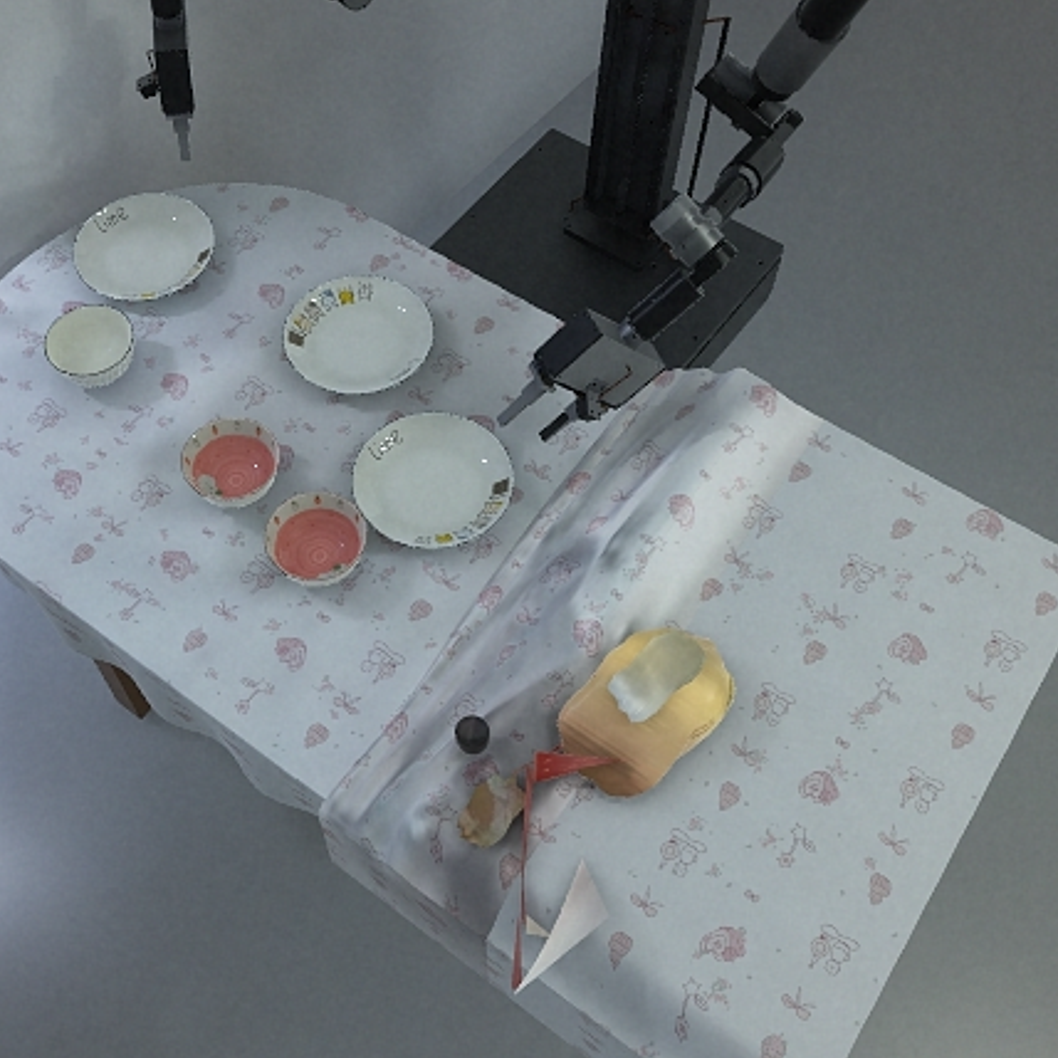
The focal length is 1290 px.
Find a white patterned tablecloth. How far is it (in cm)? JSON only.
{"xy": [604, 547], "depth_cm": 149.7}
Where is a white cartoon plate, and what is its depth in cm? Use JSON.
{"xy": [122, 263], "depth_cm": 185.5}
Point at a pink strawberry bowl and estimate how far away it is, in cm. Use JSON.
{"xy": [241, 463], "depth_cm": 167.0}
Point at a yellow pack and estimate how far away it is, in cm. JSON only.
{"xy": [671, 725], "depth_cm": 134.3}
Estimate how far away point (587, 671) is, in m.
1.424
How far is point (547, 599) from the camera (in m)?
1.490
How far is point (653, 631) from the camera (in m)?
1.391
